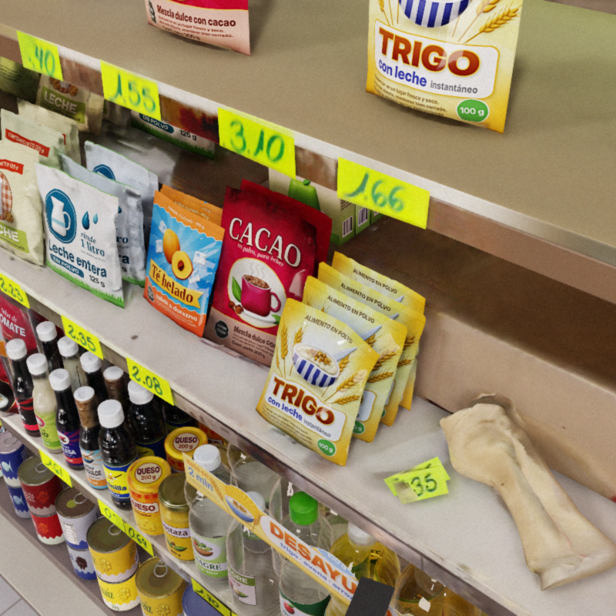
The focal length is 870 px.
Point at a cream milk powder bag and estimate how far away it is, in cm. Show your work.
Pixel: (18, 234)
Edge pixels: (5, 140), (10, 252)
Size in pixels = √((10 − 5)² + (252 − 140)²) = 112 px
Actual size ≈ 14.3 cm
Distance from the camera = focal length × actual size ÷ size in pixels = 870 × 14.3 ÷ 112 = 111.1 cm
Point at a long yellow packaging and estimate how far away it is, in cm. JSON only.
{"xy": [319, 560], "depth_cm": 68.9}
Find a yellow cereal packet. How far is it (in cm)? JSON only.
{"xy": [309, 409], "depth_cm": 77.3}
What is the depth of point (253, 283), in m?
0.86
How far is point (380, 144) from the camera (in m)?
0.55
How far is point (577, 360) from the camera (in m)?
0.70
